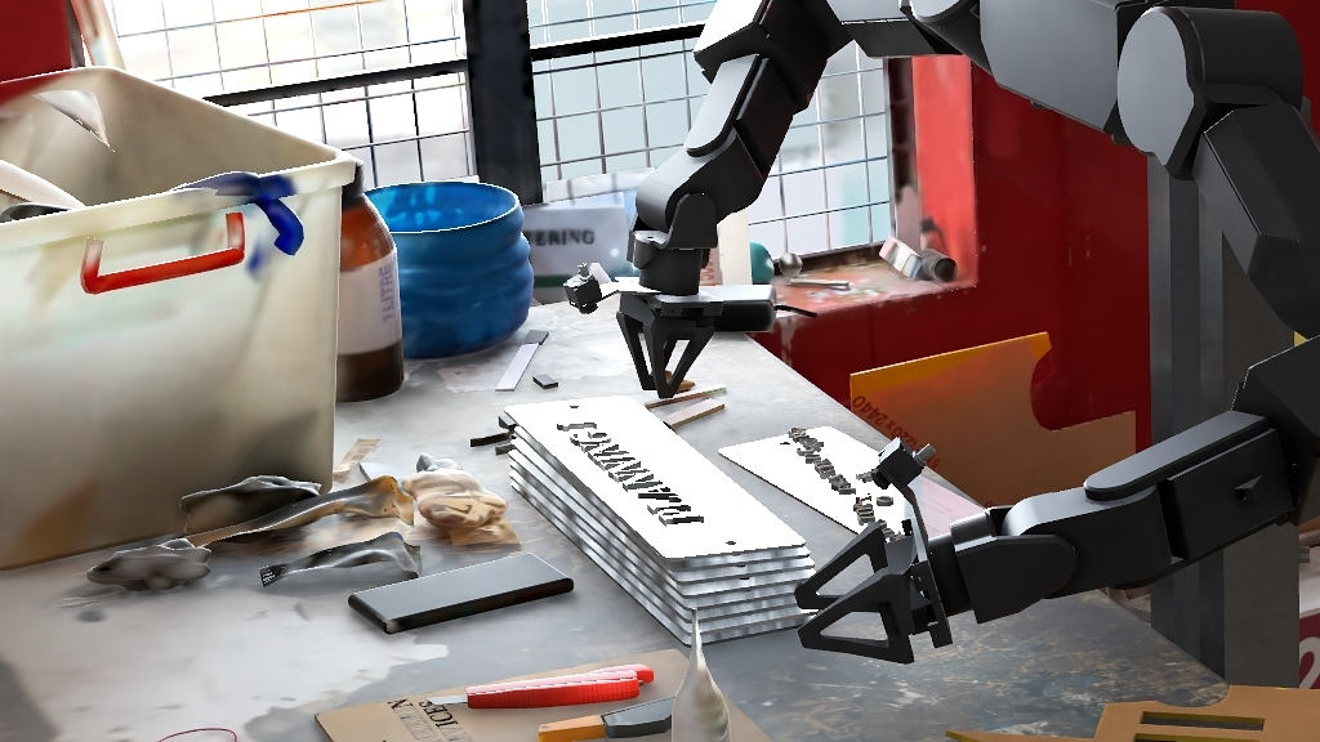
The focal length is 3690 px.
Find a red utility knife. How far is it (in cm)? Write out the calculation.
Location: (612, 683)
Edge pixels: (467, 703), (653, 679)
Apparent size = √((653 − 467)² + (703 − 679)²) = 188 px
Actual size ≈ 14.3 cm
Depth = focal length × actual size ÷ apparent size = 3690 × 14.3 ÷ 188 = 280.7 cm
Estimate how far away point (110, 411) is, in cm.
312.2
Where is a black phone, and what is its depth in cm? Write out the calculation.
Location: (453, 590)
Edge pixels: (362, 616), (559, 570)
Apparent size = √((559 − 362)² + (616 − 570)²) = 202 px
Actual size ≈ 17.0 cm
Depth = focal length × actual size ÷ apparent size = 3690 × 17.0 ÷ 202 = 310.5 cm
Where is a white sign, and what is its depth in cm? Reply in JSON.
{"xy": [694, 490], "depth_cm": 302.6}
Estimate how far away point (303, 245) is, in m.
3.160
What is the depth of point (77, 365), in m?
3.094
